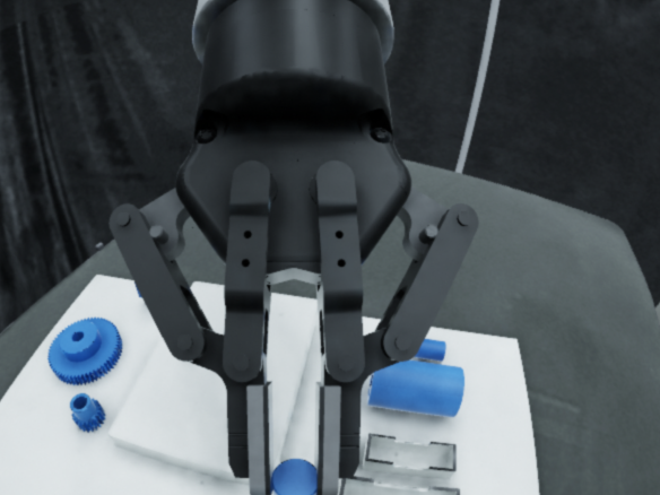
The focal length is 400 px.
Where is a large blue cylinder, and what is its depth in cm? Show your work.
Location: (428, 388)
Endpoints: (413, 412), (420, 361)
Size in pixels = √((420 − 413)² + (412 − 361)²) = 51 px
Physical size ≈ 3.2 cm
Distance from the camera = focal length × physical size / size in pixels = 400 × 3.2 / 51 = 25.1 cm
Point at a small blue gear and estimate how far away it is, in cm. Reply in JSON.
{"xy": [89, 415], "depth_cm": 23.1}
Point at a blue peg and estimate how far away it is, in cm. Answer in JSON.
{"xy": [289, 475], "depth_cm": 12.4}
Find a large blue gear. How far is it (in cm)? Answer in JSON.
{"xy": [71, 347], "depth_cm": 26.5}
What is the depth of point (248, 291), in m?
0.120
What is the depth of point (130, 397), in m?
0.243
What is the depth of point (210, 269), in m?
0.375
